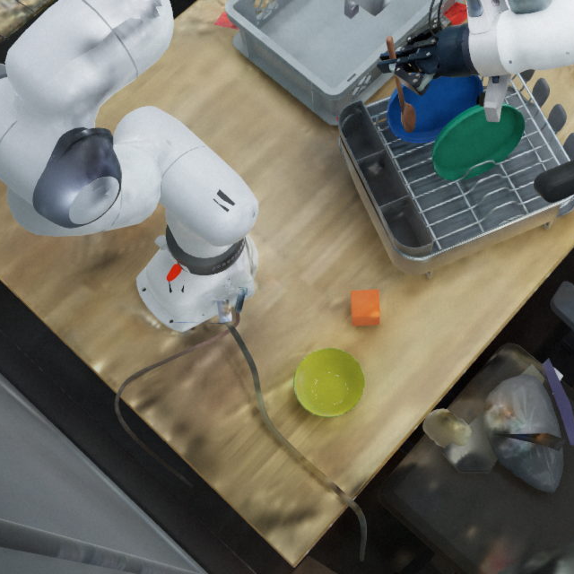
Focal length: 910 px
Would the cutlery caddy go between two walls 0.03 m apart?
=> no
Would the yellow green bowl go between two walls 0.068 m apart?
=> no
